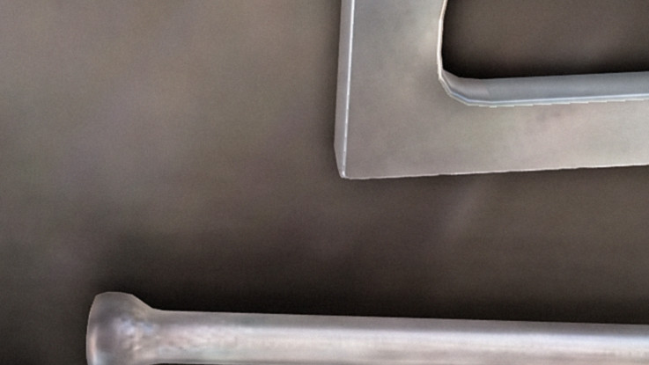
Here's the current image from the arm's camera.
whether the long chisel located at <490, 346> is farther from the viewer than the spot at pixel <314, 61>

yep

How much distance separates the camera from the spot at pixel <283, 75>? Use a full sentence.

From where the picture was taken, the spot at pixel <283, 75> is about 4.0 inches away.

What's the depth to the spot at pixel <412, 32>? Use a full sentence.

The depth of the spot at pixel <412, 32> is 3.6 inches.

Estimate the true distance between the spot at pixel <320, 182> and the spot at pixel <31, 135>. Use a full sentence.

The spot at pixel <31, 135> lies at a distance from the spot at pixel <320, 182> of about 1.6 inches.

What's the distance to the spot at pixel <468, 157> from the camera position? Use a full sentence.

The spot at pixel <468, 157> is at a depth of 4.1 inches.

